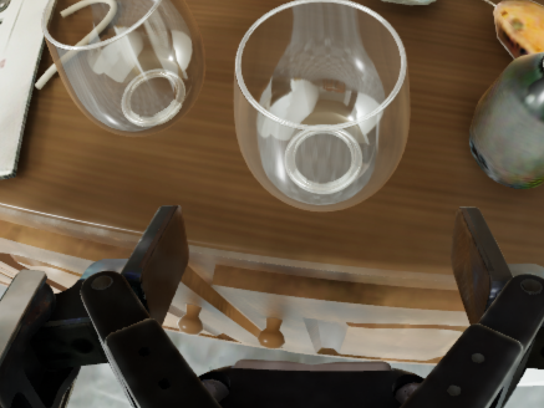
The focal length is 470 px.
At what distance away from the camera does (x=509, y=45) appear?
26.1 cm

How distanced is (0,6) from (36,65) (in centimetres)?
9.9

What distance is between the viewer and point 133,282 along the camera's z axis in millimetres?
114

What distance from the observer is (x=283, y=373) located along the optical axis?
0.086 meters

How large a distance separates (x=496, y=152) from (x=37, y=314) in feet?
0.724

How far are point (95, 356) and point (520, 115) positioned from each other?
0.203m

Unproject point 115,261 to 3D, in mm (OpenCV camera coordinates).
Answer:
(-43, 16, 123)

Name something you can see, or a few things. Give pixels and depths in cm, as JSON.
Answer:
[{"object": "stemless glass", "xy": [339, 137], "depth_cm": 17.1}]

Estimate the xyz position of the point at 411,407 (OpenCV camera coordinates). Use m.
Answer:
(0.021, 0.033, 0.069)

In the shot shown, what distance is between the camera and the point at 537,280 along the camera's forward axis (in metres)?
0.096

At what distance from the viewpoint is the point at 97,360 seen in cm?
11.0

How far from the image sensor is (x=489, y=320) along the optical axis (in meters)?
0.088

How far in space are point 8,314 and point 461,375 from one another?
9.4 centimetres

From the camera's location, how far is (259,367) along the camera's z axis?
0.089m

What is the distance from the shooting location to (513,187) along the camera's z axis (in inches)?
9.61

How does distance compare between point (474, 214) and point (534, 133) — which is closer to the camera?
point (474, 214)

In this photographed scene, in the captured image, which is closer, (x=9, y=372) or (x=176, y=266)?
(x=9, y=372)
